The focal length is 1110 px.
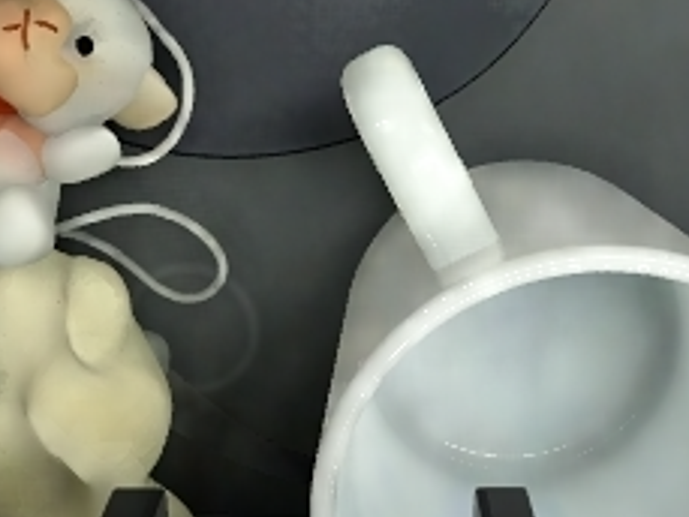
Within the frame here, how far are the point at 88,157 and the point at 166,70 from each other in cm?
2.7

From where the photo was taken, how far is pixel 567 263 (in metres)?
0.14

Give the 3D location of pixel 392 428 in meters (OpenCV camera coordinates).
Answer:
(0.010, 0.036, 0.232)

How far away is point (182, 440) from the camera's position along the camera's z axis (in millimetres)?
246

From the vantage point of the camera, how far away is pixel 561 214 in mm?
165

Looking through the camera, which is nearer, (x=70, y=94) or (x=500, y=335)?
(x=70, y=94)

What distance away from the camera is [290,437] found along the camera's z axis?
24.5 cm

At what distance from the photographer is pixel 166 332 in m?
0.24

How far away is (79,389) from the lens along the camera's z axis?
0.21 m

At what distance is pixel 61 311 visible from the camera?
0.688 feet

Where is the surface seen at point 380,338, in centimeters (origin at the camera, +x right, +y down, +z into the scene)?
(0.5, 1.1, 14.9)

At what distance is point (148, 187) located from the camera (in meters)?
0.23

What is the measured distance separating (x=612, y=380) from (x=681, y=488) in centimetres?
3.5

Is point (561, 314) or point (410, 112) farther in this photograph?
point (561, 314)

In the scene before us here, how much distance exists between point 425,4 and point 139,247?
0.08 m

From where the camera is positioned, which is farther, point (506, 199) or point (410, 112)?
point (506, 199)

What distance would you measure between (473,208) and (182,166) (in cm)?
9.2
